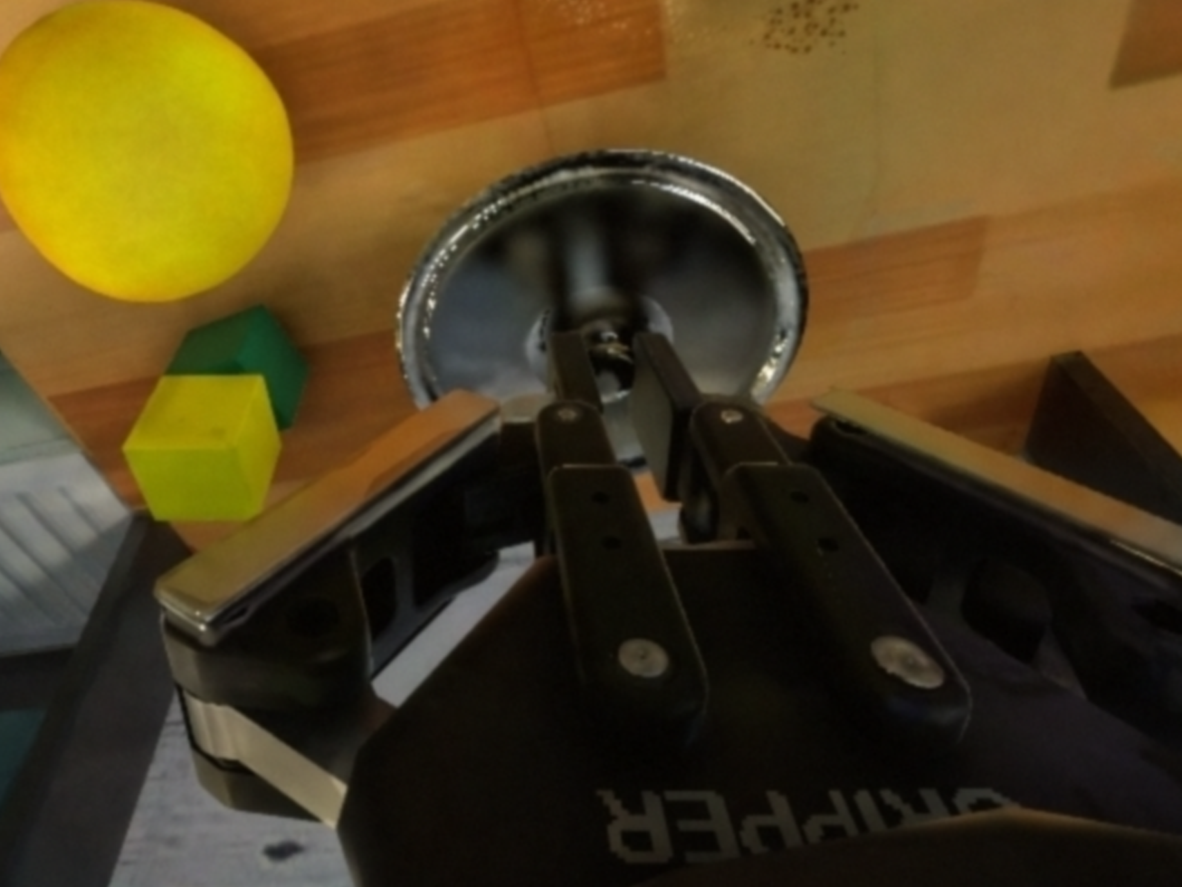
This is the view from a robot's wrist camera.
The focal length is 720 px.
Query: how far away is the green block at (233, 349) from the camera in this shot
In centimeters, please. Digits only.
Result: 20.9
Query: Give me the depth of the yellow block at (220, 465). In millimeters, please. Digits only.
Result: 187
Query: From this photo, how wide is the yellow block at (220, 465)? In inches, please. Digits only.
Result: 1.8
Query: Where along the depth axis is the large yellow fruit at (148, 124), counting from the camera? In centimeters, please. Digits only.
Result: 14.2
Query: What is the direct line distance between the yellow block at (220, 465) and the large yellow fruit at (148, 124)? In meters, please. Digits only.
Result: 0.087
